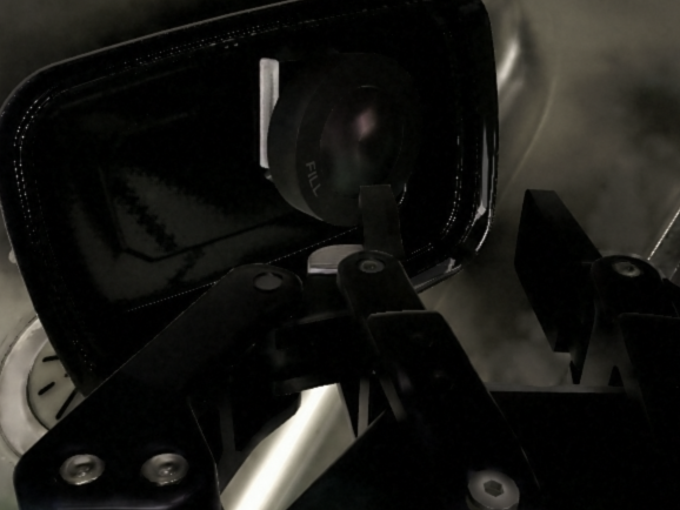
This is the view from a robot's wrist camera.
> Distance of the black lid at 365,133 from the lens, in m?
approx. 0.333m
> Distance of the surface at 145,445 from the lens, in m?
approx. 0.087m
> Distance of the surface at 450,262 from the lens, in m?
approx. 0.375m
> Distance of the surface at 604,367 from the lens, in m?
approx. 0.114m
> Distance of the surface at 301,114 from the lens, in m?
approx. 0.300m
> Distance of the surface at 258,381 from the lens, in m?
approx. 0.127m
